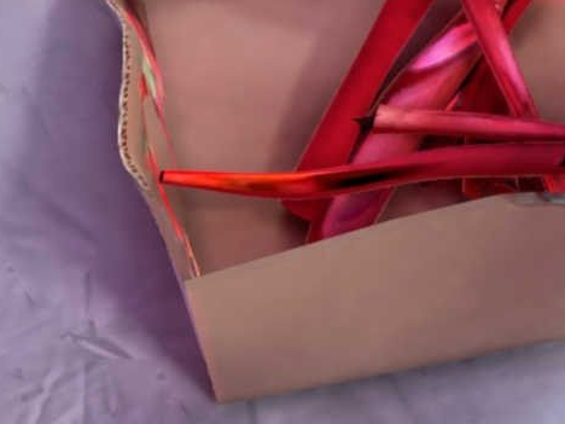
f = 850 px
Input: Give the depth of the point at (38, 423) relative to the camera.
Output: 35.3cm.
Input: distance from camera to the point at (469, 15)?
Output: 40.3cm.
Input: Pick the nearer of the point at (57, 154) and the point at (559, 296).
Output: The point at (559, 296).
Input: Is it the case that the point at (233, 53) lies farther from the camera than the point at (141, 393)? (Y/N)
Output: Y.
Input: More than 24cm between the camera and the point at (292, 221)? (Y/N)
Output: Y.
